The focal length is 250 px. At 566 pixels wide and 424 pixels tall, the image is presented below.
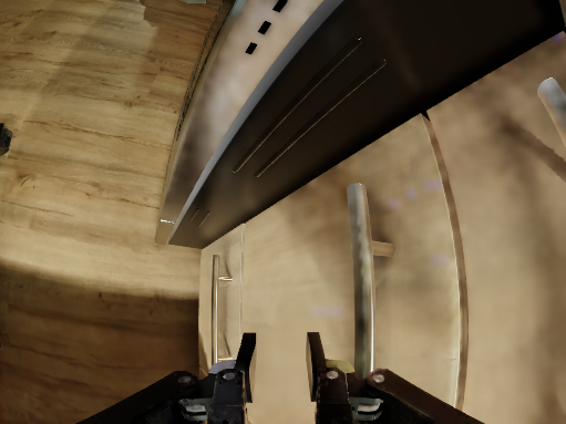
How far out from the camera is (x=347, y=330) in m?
0.166

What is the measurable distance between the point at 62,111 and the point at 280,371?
95.4 cm

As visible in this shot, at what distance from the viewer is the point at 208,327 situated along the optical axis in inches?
18.80

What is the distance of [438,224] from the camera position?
0.123m

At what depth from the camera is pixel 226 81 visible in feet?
0.464

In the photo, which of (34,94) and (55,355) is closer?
(55,355)

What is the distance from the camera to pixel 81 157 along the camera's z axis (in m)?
0.580

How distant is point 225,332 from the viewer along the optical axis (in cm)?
38.5

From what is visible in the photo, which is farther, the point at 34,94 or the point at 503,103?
the point at 34,94

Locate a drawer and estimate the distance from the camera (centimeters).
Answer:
(218, 262), 38.4 centimeters

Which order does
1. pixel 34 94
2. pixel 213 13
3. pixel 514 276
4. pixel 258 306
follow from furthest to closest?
pixel 213 13
pixel 34 94
pixel 258 306
pixel 514 276

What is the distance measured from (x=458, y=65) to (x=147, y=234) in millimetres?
748

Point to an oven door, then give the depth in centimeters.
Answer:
[217, 92], 15.0 centimeters

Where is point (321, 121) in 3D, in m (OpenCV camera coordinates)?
(0.030, -0.070, 0.183)

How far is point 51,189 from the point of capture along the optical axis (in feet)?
1.668

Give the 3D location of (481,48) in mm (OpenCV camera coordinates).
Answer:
(121, -100, 95)

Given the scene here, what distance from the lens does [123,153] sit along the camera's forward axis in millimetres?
659

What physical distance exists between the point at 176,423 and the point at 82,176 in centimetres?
76.8

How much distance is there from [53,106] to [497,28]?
1.046 metres
